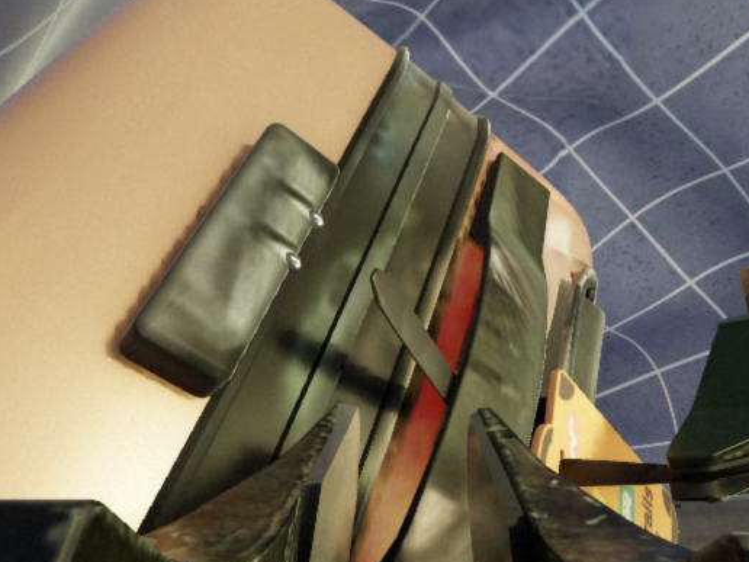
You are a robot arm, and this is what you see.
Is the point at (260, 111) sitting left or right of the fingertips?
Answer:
Left
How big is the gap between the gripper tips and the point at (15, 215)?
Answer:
9.9 cm
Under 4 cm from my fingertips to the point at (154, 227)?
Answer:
No
